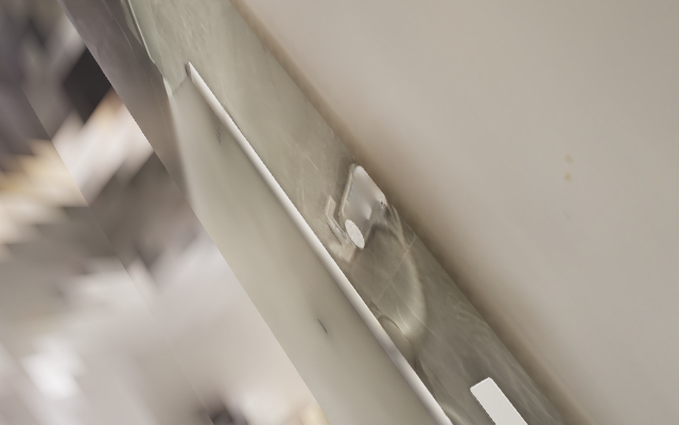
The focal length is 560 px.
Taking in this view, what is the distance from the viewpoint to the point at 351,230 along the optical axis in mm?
824

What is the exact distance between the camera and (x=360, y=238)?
2.665 feet

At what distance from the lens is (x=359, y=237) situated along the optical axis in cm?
81.4
